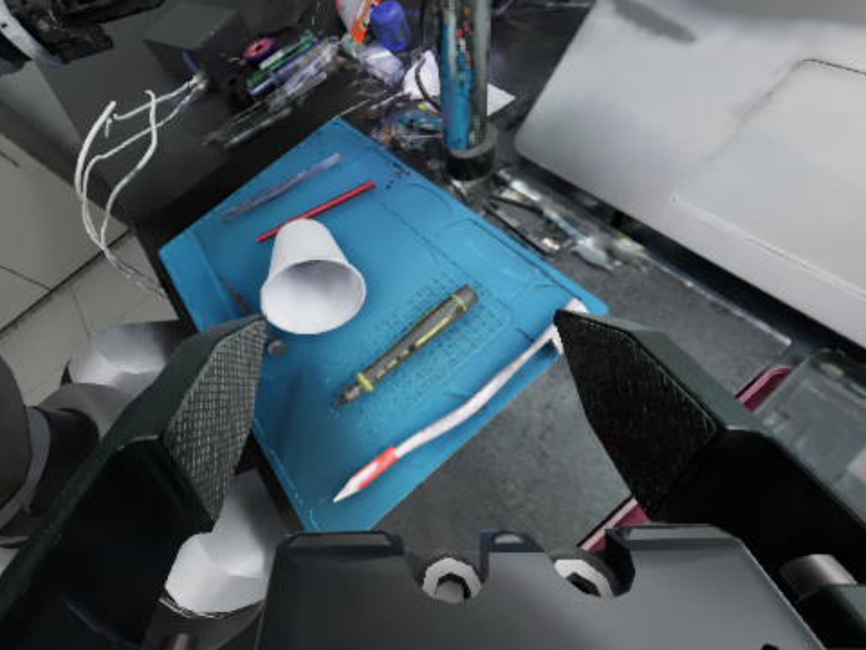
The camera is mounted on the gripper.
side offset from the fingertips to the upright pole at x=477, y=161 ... Right: 7 centimeters
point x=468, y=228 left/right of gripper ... Right
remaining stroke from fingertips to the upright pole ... 22 centimeters
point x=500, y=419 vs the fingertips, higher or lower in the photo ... Lower
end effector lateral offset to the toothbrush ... Right: 4 centimeters
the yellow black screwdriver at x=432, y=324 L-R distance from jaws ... Right: 3 centimeters
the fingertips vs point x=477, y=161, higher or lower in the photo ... Lower
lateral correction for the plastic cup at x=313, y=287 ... Left: 6 centimeters
